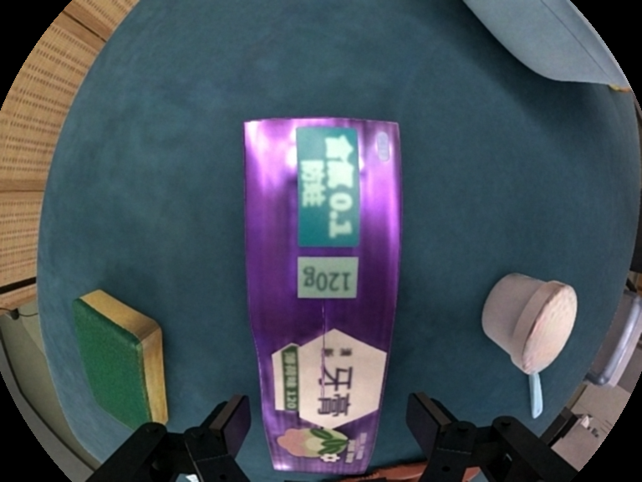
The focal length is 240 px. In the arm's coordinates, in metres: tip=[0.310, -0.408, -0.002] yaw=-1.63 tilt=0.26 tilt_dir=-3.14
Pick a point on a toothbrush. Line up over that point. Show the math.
Toothbrush: at (537, 393)
Spot straight below the gripper: (327, 387)
Error right in the picture ≈ 0.213 m
Error up in the picture ≈ -0.066 m
Picture right, in the arm's axes = (cos(yaw), sin(yaw)) = (cos(-1.63), sin(-1.63)) = (-0.059, -0.998)
Picture up, in the arm's axes = (-sin(yaw), cos(yaw)) = (0.998, -0.059)
Move = error right × picture right + error up × picture up = 0.213 × (-0.059, -0.998) + (-0.066) × (0.998, -0.059) = (-0.078, -0.209) m
Target = tip + move = (0.310, -0.408) + (-0.078, -0.209) = (0.232, -0.617) m
Distance to move = √((-0.078)² + (-0.209)²) = 0.223 m
Already lined up (within 0.02 m)? 0.223 ≥ 0.02, so no
